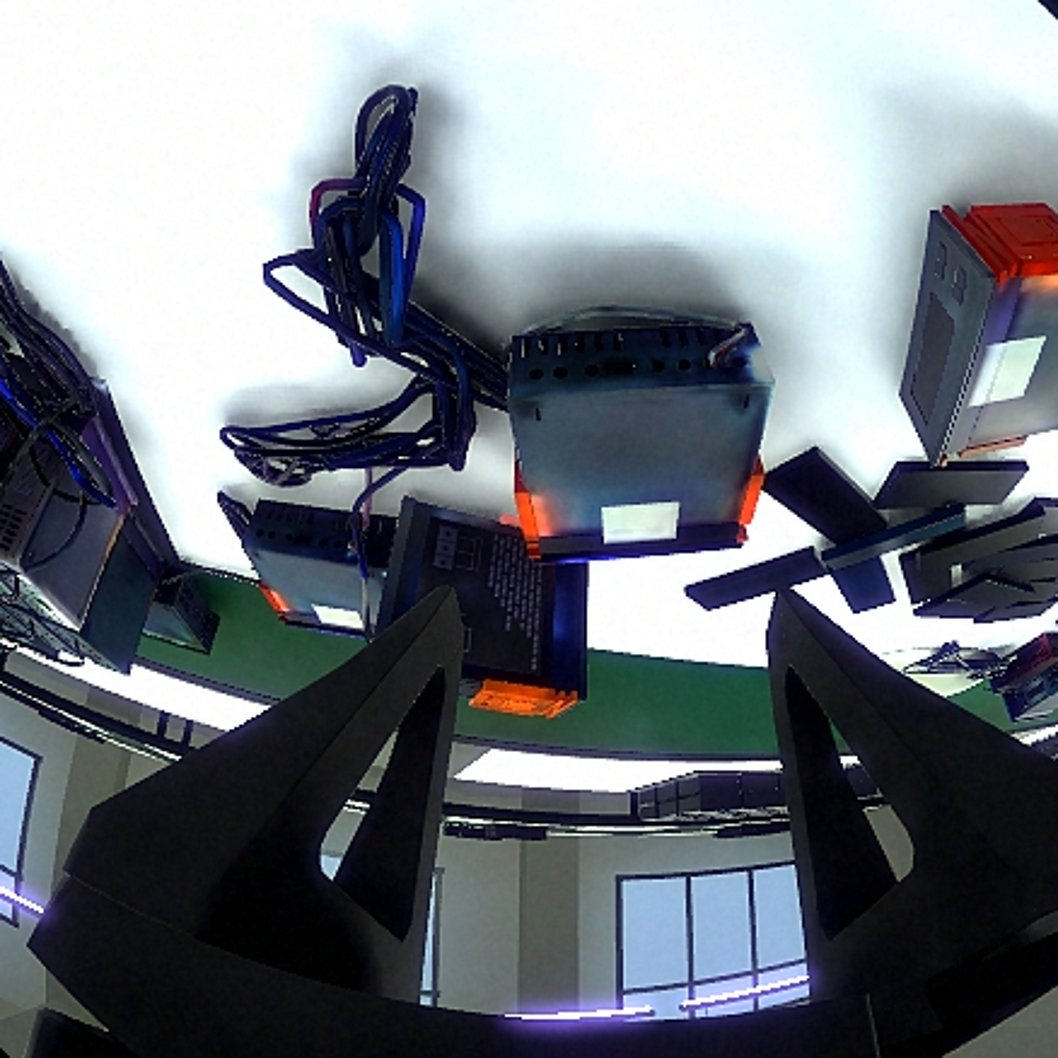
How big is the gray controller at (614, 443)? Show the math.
Physical span ≈ 7.2 cm
Opposite edges: (514, 450), (763, 434)
Apparent span = √((763 − 514)² + (450 − 434)²) = 250 px
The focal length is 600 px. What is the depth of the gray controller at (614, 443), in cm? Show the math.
Distance = focal length × physical span / apparent span = 600 × 7.2 / 250 = 17.3 cm
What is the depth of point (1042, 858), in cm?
3.3
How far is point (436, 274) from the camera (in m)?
0.160
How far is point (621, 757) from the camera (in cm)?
73.6
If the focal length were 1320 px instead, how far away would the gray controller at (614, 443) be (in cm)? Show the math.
Distance = focal length × physical span / apparent span = 1320 × 7.2 / 250 = 38.0 cm
